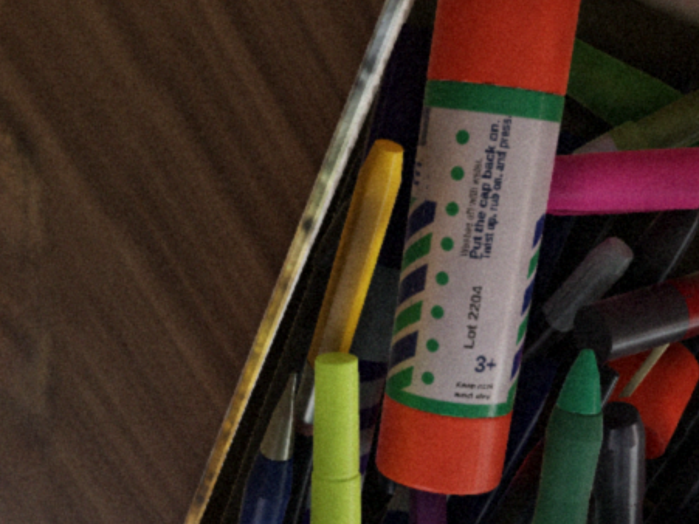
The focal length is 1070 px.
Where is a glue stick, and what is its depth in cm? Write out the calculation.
Location: (513, 87)
Endpoints: (409, 206), (542, 227)
Size in pixels = √((542 - 409)² + (227 - 206)²) = 135 px
Physical size ≈ 2.6 cm
Distance from the camera = focal length × physical size / size in pixels = 1070 × 2.6 / 135 = 20.6 cm
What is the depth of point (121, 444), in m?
0.296
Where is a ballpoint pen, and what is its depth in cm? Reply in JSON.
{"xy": [550, 517], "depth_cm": 21.3}
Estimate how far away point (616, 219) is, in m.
0.259
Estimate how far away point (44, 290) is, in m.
0.281
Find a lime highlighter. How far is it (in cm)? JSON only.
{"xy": [332, 441], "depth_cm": 20.6}
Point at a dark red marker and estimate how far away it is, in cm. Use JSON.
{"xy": [647, 315], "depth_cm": 21.3}
